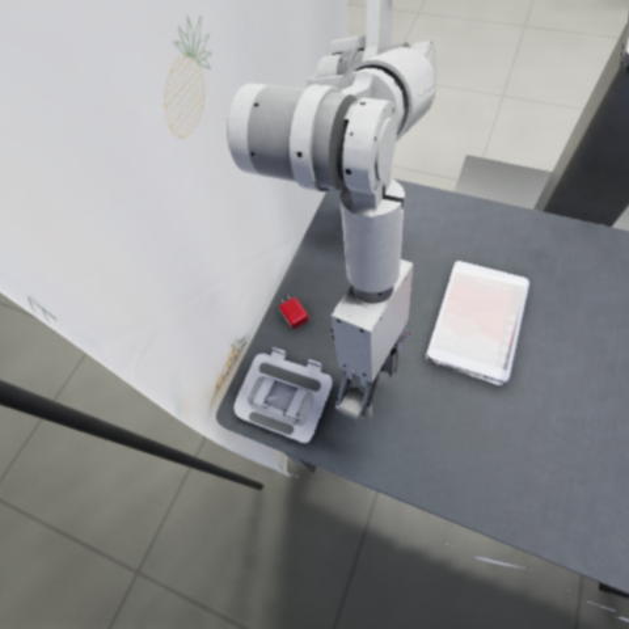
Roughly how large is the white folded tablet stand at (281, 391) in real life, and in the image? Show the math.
Physical size ≈ 14.3 cm
Edge pixels: (245, 377), (323, 407)
Apparent size = √((323 - 245)² + (407 - 377)²) = 84 px
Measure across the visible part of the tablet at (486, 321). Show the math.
Physical size ≈ 13.2 cm
Edge pixels: (440, 310), (518, 330)
Apparent size = √((518 - 440)² + (330 - 310)²) = 81 px
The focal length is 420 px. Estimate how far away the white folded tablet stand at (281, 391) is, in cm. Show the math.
Depth = focal length × physical size / apparent size = 420 × 14.3 / 84 = 71.5 cm
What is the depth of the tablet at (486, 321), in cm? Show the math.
Depth = focal length × physical size / apparent size = 420 × 13.2 / 81 = 68.4 cm
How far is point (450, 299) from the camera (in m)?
0.74
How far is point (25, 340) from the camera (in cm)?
166.6
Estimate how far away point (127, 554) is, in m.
1.29
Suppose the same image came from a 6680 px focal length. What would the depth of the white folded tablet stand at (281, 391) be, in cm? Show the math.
Depth = focal length × physical size / apparent size = 6680 × 14.3 / 84 = 1137.2 cm
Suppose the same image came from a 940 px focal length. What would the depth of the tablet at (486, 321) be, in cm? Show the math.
Depth = focal length × physical size / apparent size = 940 × 13.2 / 81 = 153.2 cm
